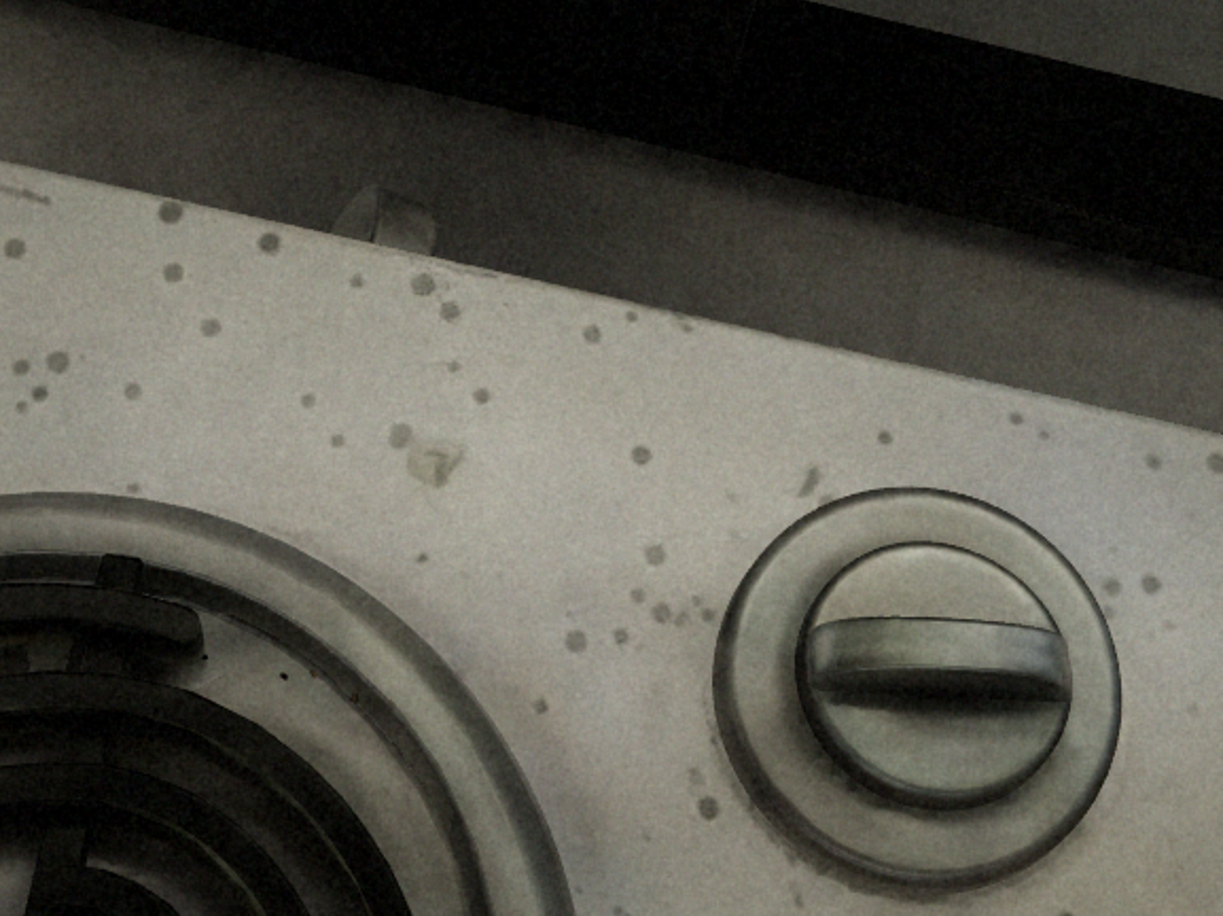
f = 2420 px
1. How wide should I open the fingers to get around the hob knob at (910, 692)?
36 millimeters.
